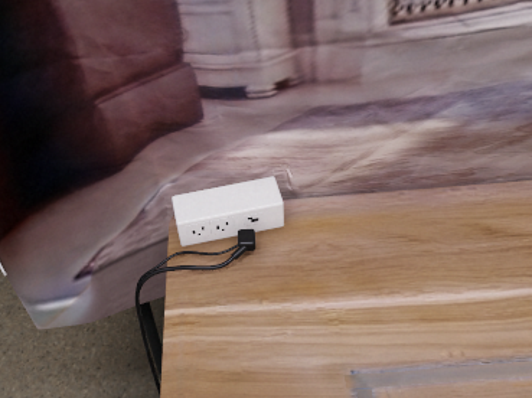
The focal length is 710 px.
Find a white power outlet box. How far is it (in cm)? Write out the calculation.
Location: (266, 202)
Endpoints: (178, 232), (283, 211)
Size in the image = √((283 − 178)² + (232 − 211)²) = 107 px
Real size ≈ 13.5 cm
Depth = focal length × real size ÷ size in the image = 710 × 13.5 ÷ 107 = 89.6 cm
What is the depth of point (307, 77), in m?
0.761
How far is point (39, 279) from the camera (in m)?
0.990
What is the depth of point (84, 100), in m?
0.831
